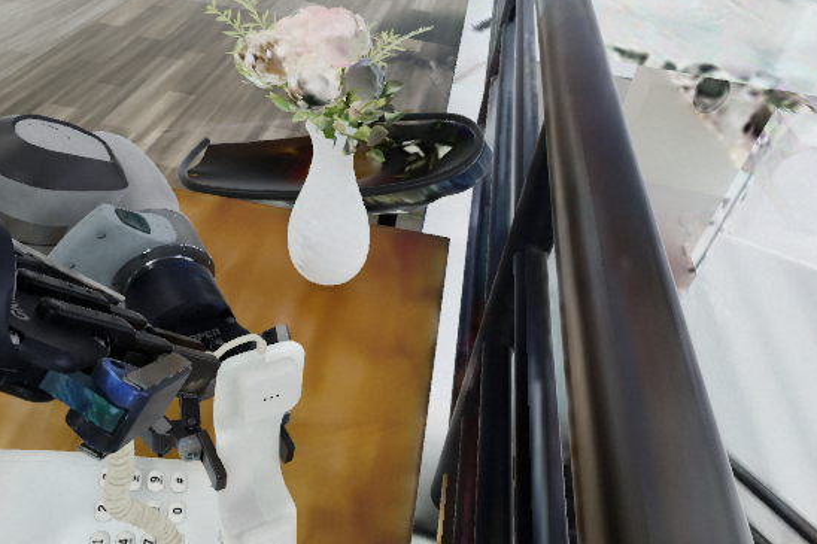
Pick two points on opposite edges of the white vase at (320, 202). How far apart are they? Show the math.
Physical size ≈ 8.2 cm
Edge pixels: (296, 199), (365, 210)
Size in the image = sqrt((365 - 296)^2 + (210 - 199)^2) = 70 px
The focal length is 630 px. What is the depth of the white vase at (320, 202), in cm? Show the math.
Distance from the camera = focal length * physical size / size in the image = 630 * 8.2 / 70 = 73.8 cm
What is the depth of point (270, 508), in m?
0.45
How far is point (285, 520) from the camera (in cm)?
45.1
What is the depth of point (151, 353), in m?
0.28
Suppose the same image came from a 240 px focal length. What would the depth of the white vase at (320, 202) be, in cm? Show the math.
Distance from the camera = focal length * physical size / size in the image = 240 * 8.2 / 70 = 28.1 cm
